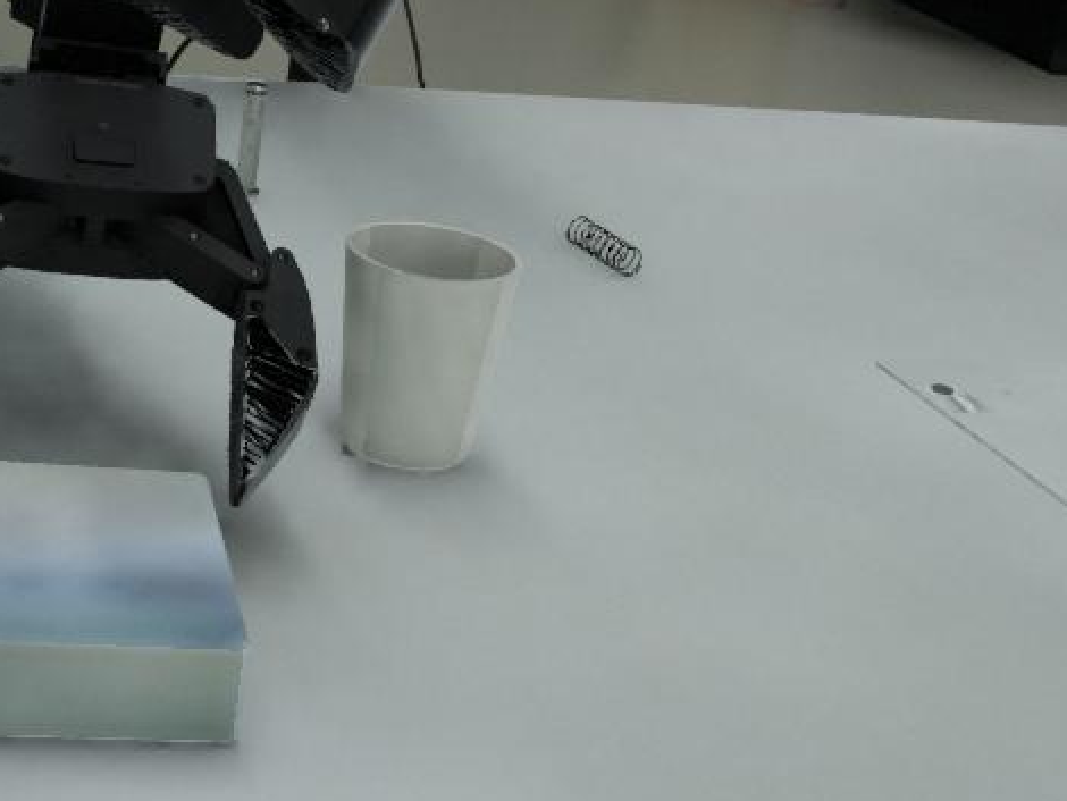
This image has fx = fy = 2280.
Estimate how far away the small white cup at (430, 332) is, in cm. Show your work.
True span: about 10.0 cm
Edges: (425, 471), (434, 225)
Span in pixels = sqrt((434 - 425)^2 + (471 - 225)^2) = 246 px
Depth = focal length * true span / span in pixels = 2280 * 10.0 / 246 = 92.7 cm
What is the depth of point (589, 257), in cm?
117.8
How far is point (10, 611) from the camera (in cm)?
66.2
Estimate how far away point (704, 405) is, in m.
1.01
